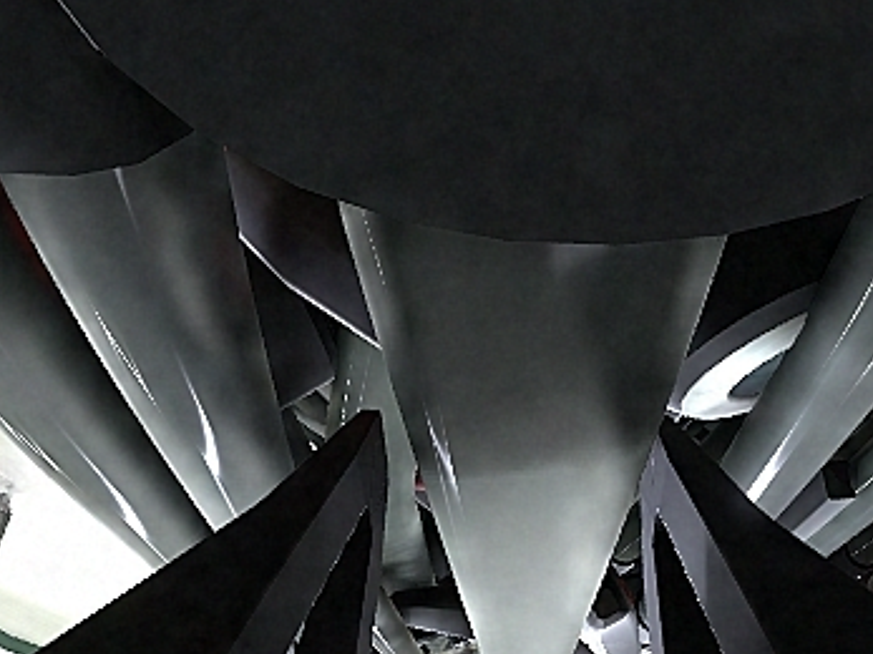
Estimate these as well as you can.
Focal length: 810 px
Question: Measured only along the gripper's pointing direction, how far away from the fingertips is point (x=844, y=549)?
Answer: Approx. 0.157m.

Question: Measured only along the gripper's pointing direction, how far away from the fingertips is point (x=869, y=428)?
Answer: Approx. 0.145m.

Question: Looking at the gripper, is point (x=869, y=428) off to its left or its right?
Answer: I'd say right.

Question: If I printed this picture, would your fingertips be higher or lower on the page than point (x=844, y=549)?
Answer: The fingertips are higher in the picture.

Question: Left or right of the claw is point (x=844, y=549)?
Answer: Right, that's it.

